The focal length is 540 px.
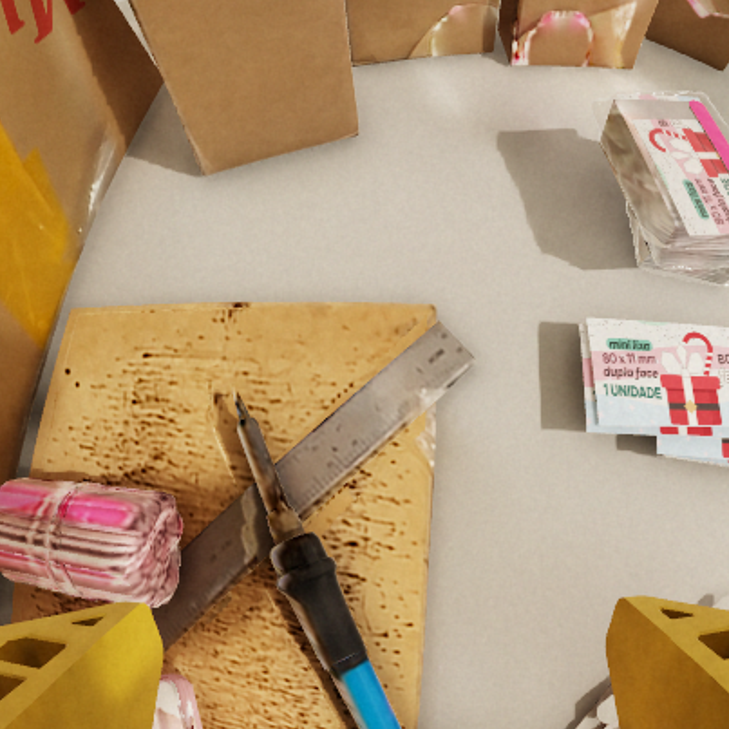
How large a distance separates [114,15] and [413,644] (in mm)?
351

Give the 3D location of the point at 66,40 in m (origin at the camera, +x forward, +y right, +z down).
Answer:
(0.209, -0.147, -0.162)

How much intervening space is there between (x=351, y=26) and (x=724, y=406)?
302 millimetres

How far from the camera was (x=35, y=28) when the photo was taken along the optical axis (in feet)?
0.597

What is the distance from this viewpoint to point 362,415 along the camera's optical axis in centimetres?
23.0

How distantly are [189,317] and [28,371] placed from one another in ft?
0.296

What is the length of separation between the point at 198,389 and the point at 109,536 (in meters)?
0.087

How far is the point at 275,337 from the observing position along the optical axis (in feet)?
0.816

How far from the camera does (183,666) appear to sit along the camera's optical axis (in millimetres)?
194

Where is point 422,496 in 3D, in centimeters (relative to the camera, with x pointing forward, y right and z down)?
(21.6, 2.3, 5.4)

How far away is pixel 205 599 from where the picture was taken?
0.204 m

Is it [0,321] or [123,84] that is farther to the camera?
[123,84]

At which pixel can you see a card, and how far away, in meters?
(662,386), 0.211 meters

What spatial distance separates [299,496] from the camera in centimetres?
21.8

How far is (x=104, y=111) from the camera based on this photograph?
0.265 metres

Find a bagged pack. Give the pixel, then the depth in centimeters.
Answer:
[679, 181], 20.1 centimeters

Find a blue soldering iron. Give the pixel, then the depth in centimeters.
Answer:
[333, 644], 17.9 centimeters

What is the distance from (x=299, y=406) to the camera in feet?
0.771

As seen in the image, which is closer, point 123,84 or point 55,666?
point 55,666

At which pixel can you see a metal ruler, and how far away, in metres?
(389, 415), 0.229 metres

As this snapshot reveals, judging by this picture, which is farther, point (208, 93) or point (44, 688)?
point (208, 93)
